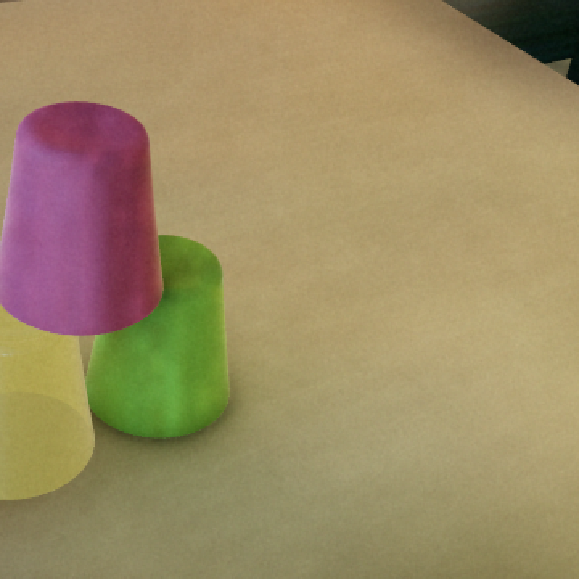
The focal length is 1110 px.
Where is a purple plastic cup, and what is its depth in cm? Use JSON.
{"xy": [94, 274], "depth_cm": 47.6}
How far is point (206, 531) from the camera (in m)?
0.52
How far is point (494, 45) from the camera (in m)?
1.06
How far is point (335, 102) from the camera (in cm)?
90.8
